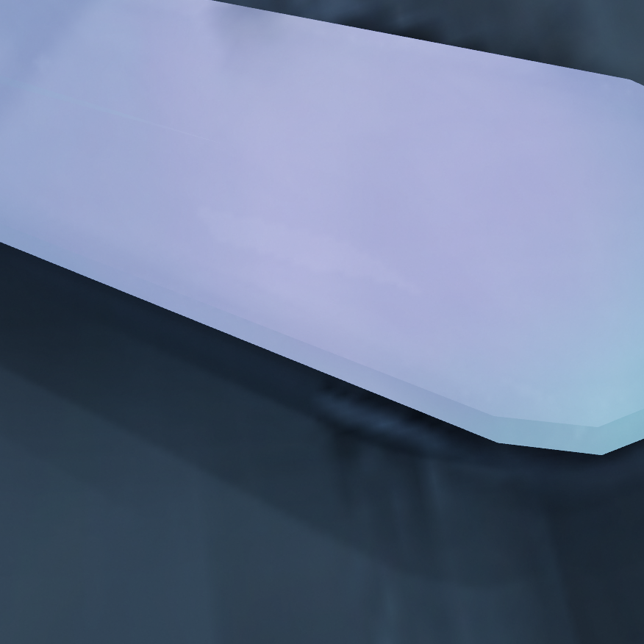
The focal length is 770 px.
What's the distance from my viewpoint to point (197, 277) (centimetres)?
Answer: 16.4 centimetres
Of point (218, 73) and point (464, 201), which lies nearer to the camera?
Answer: point (464, 201)
How far is the pale lavender rounded slab located at (202, 175) from where the picture was taken (centimetres)?
Answer: 16.8 centimetres
Please tell me the depth of point (567, 172) as seen from the camera. Use centimetres.
Answer: 14.4 centimetres
depth from camera for point (589, 200)
Use centimetres.
Answer: 14.2 centimetres
What's the distance to point (295, 334) from the camera position (centimetres)?
Answer: 15.5 centimetres
How far does the camera sit from point (107, 264) (centimetres)?
Answer: 17.4 centimetres
How distant is point (589, 200) from the pale lavender rounded slab located at (202, 175) (centimetres)?
Answer: 8.0 centimetres
